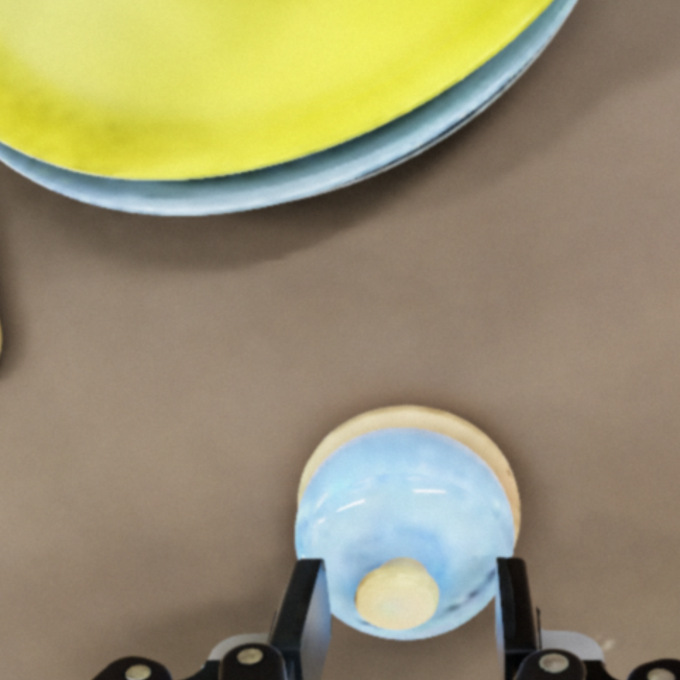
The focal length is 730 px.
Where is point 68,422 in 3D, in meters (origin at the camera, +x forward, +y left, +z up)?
(0.221, 0.087, -0.024)

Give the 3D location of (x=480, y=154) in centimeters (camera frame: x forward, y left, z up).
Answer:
(18.2, -3.5, 4.8)

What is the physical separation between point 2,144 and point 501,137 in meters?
0.126

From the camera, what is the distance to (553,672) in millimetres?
111

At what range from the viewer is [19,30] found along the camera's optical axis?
0.167 metres

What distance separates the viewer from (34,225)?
207mm

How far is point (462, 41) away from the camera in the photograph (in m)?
0.151

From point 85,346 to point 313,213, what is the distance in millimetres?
81

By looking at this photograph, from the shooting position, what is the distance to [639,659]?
20.7cm

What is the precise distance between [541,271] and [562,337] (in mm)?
19

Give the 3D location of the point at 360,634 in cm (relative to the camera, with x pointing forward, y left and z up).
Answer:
(22.1, -0.5, -9.4)

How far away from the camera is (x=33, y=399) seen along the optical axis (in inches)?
8.70

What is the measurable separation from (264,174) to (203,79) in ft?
0.091

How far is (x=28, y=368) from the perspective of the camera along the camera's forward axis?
219 millimetres

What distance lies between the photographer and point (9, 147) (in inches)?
6.59

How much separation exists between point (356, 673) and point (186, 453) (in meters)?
0.093

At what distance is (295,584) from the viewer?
0.152 metres
